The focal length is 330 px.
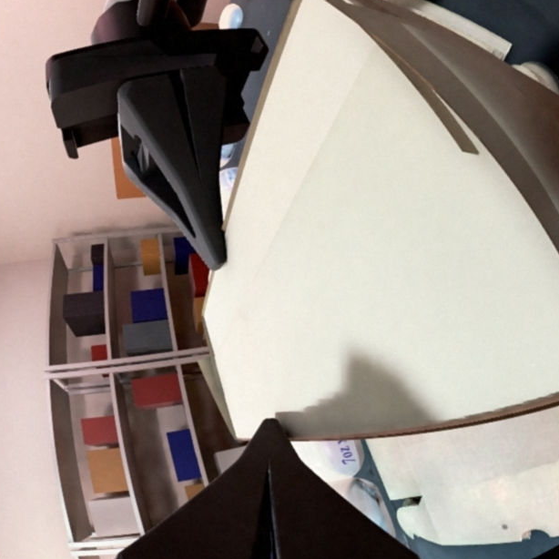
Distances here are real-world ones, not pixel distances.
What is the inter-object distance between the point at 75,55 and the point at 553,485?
0.304m

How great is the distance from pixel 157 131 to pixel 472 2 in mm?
204

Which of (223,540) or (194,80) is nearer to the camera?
(223,540)

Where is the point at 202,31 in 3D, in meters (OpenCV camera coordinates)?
(-0.035, -0.110, 0.117)

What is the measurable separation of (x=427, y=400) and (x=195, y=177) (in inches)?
4.17

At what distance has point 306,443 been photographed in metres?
0.300

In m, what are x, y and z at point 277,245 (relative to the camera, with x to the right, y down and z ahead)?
(-0.001, -0.009, 0.083)

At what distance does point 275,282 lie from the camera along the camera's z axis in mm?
87

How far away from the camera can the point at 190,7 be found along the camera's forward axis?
0.159 metres

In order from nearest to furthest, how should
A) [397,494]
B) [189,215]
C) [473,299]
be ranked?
[473,299]
[189,215]
[397,494]

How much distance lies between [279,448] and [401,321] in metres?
0.051

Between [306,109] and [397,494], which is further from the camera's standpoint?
[397,494]

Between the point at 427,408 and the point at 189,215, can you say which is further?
the point at 189,215

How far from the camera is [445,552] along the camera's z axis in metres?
0.194

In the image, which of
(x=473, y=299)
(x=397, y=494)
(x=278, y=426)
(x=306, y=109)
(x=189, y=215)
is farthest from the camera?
(x=397, y=494)

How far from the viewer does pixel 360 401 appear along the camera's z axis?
0.057 metres

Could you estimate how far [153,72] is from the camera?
0.103 m

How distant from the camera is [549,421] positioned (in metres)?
0.121

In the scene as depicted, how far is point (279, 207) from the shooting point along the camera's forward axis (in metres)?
0.078

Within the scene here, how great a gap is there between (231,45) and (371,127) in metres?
0.127

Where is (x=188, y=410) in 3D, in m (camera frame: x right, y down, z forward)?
(-0.521, 0.754, 1.769)

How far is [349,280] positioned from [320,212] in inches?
0.57

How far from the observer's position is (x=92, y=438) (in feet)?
5.086
